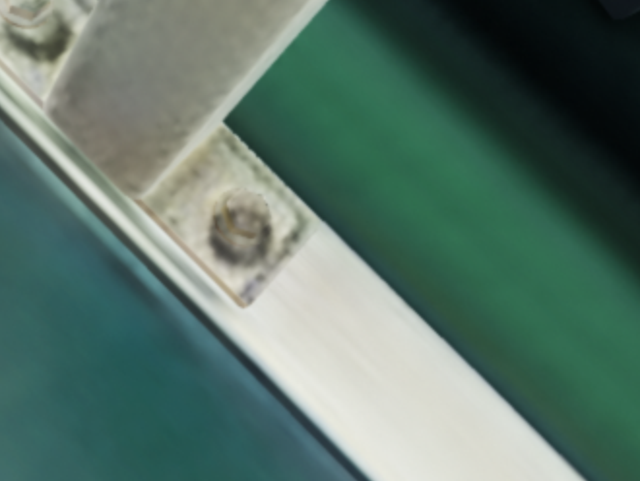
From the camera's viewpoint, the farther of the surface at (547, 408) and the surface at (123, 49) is the surface at (547, 408).
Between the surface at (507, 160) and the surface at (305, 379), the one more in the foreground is the surface at (305, 379).
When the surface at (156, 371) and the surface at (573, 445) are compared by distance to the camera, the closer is the surface at (156, 371).
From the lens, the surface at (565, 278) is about 0.36 metres away.
